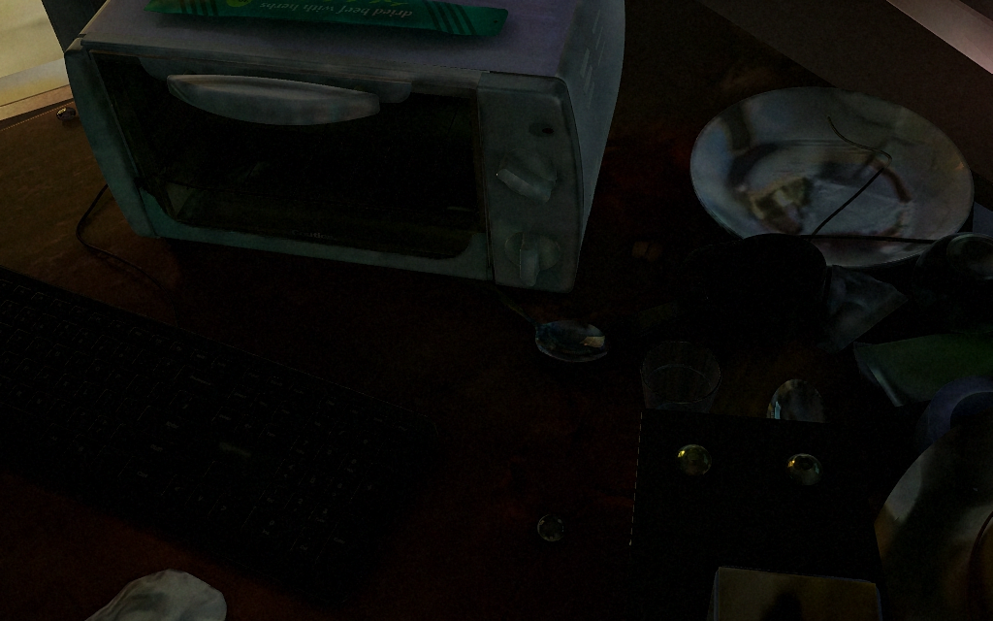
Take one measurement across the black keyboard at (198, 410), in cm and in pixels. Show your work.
Actual size ~ 14.3 cm
Opposite edges: (157, 527), (223, 343)
Size in pixels = sqrt((223 - 157)**2 + (527 - 343)**2) = 195 px
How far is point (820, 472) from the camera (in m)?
0.378
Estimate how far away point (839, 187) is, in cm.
86.3
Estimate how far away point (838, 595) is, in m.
0.302
